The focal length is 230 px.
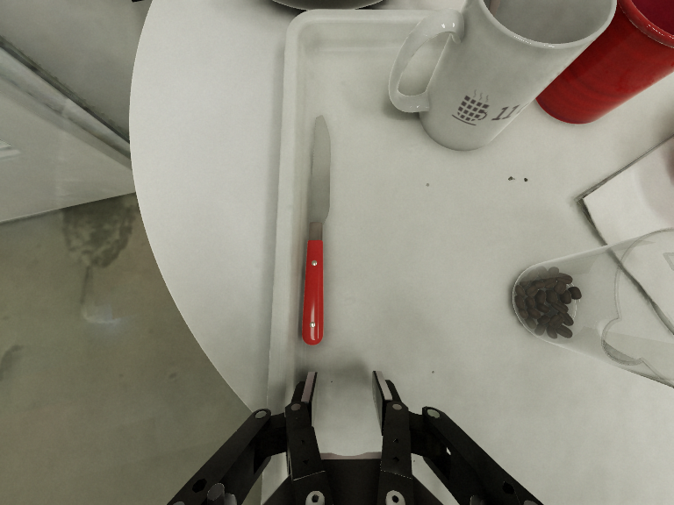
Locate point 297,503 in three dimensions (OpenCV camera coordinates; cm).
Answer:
(-1.3, 8.2, 7.6)

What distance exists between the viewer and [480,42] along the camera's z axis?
14.2 centimetres

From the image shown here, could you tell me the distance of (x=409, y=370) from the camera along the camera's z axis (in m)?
0.19

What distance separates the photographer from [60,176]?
0.81 m

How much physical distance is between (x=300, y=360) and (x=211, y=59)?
1.046 feet

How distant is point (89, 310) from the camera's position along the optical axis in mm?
910

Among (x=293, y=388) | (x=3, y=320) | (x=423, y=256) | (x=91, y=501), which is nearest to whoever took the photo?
(x=293, y=388)

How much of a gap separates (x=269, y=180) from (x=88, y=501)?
1357 mm

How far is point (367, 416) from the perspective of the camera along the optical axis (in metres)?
0.18

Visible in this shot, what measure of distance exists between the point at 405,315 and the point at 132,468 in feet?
4.03

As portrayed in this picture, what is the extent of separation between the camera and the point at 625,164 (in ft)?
0.72

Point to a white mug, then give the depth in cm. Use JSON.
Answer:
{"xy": [491, 51], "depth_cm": 14.0}

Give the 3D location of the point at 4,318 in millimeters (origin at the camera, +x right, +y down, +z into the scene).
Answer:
(-1301, 259, 905)

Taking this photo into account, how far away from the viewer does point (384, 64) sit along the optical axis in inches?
9.41

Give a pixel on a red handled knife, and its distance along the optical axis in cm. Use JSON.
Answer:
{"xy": [316, 226], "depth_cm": 20.2}

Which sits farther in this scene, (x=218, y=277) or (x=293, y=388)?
(x=218, y=277)

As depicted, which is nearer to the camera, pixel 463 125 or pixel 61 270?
pixel 463 125

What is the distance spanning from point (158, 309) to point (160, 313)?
0.02m

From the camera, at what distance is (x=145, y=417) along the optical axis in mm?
846
